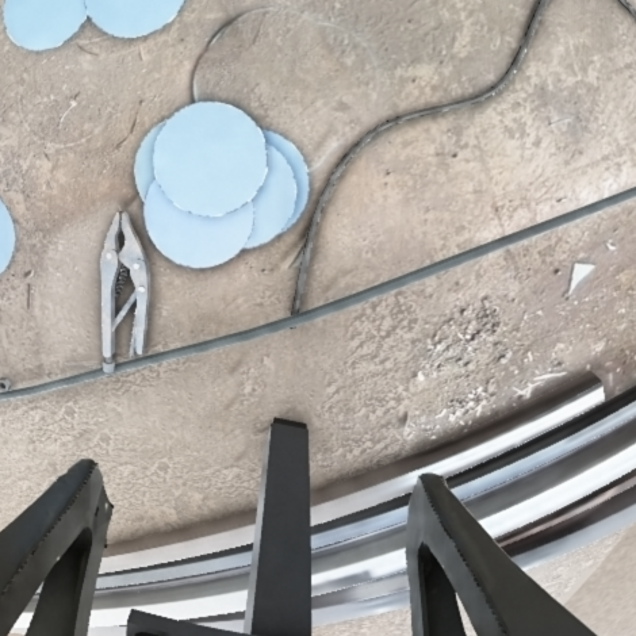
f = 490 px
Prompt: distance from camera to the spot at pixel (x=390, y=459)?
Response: 60.9 cm from the camera.

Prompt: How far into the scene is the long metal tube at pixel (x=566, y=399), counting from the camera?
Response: 55.3 cm or so.

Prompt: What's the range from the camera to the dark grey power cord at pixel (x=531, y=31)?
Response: Roughly 42.2 cm from the viewpoint.

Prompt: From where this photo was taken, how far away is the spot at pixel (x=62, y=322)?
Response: Roughly 52.5 cm.

